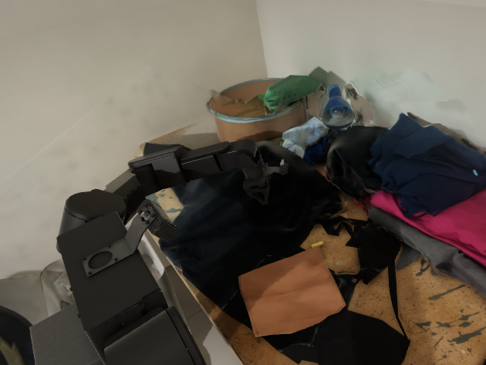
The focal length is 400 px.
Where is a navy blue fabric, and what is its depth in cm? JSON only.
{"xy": [425, 185], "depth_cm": 114.6}
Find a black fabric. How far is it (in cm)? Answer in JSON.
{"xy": [355, 177], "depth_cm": 131.5}
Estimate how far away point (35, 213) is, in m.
1.79
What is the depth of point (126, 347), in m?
0.54
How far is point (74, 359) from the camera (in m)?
0.66
